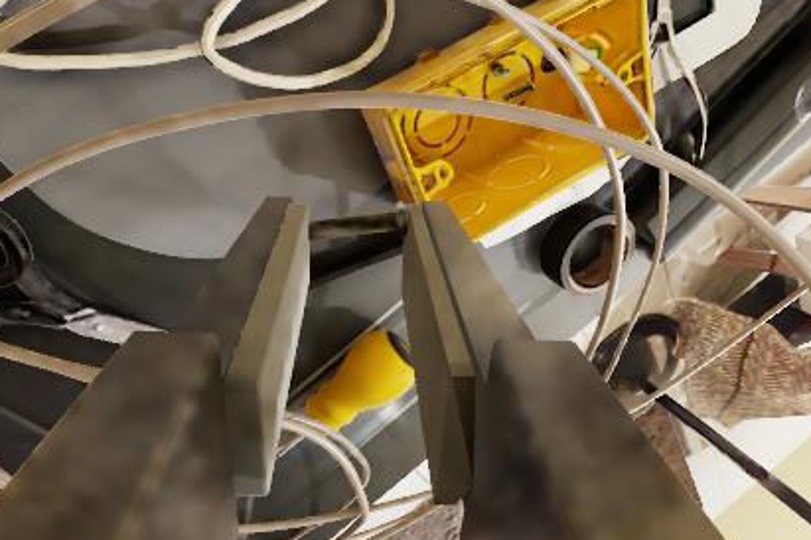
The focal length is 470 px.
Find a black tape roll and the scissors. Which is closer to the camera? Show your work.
Black tape roll: at (583, 215), depth ≈ 24.8 cm
Scissors: at (58, 314), depth ≈ 17.7 cm
Comparison: 17.7 < 24.8
Closer to the camera: scissors
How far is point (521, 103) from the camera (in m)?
0.216
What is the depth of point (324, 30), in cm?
17.8
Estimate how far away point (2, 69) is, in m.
0.150
